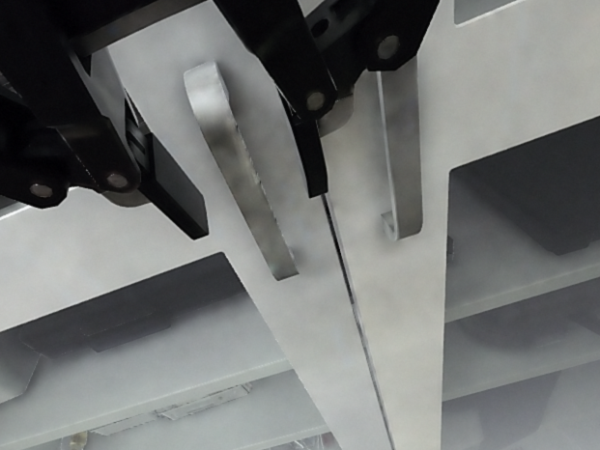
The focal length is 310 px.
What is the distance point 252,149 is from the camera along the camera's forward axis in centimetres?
15.0

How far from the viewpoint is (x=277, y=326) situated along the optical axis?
225mm

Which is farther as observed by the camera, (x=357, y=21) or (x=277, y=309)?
(x=277, y=309)

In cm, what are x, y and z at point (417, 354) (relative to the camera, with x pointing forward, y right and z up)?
(28.1, 10.3, -12.1)

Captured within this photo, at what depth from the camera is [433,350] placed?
0.28 m

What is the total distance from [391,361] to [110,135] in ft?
0.93

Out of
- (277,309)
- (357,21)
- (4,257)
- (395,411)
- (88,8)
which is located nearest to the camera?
(88,8)

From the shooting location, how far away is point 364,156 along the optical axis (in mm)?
163

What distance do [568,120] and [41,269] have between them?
0.28 meters

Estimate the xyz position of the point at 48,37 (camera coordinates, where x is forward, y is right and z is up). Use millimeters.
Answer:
(52, -42, 30)

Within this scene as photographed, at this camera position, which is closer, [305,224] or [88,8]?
[88,8]

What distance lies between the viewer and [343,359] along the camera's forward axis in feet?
0.87

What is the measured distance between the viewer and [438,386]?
0.33 metres

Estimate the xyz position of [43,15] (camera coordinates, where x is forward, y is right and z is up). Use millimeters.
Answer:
(50, -41, 32)

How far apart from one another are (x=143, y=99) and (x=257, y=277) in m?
0.11

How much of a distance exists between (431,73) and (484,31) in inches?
0.89

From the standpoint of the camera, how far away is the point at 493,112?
0.538 ft

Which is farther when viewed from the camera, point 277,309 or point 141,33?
point 277,309

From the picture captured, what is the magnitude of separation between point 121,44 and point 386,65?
9.8 centimetres

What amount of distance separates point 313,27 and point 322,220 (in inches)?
4.22

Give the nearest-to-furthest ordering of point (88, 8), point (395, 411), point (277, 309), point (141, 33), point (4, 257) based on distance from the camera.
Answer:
point (88, 8) → point (141, 33) → point (4, 257) → point (277, 309) → point (395, 411)

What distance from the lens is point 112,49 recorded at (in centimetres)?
11.9

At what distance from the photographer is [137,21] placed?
6.1cm
